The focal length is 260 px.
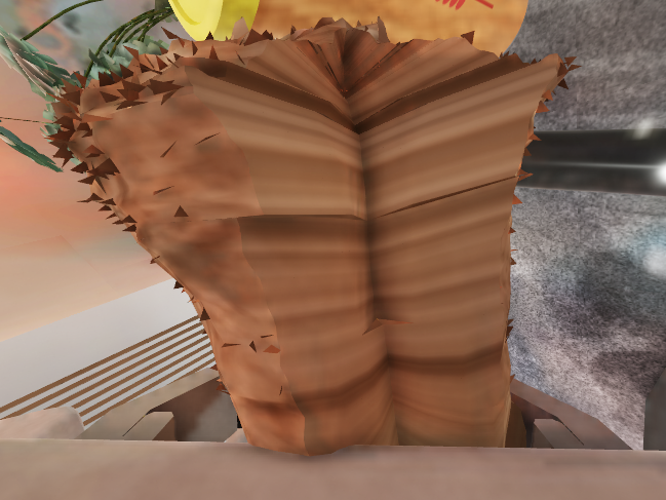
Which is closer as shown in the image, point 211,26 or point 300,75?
point 300,75

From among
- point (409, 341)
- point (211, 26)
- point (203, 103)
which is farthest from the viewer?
point (211, 26)

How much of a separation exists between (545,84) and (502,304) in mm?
29

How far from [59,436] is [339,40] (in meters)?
0.270

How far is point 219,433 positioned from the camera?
71 mm

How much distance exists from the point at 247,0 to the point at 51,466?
0.106 m

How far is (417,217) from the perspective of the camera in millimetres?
38

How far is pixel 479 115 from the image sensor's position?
0.102 ft

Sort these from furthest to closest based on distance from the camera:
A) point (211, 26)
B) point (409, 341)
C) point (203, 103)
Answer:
point (211, 26) → point (409, 341) → point (203, 103)

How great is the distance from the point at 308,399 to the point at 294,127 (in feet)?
0.113

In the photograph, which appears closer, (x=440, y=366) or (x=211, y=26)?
(x=440, y=366)

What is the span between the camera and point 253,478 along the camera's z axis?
0.111 ft

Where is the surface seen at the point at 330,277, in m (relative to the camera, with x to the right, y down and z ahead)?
(0.000, 0.004, 0.037)

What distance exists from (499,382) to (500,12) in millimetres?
198

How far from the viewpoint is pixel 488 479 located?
0.102 feet

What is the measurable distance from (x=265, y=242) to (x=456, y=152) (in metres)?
0.028

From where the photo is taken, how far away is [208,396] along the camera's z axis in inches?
2.68

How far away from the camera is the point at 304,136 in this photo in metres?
0.030

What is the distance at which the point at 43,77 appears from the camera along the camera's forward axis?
0.744 metres

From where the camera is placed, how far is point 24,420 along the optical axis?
0.640 feet

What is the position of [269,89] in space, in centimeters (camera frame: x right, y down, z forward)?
(-0.6, -1.7, 2.7)

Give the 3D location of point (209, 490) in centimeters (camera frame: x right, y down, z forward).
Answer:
(-1.4, 2.8, 3.3)

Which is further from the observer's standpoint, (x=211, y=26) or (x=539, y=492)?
(x=211, y=26)
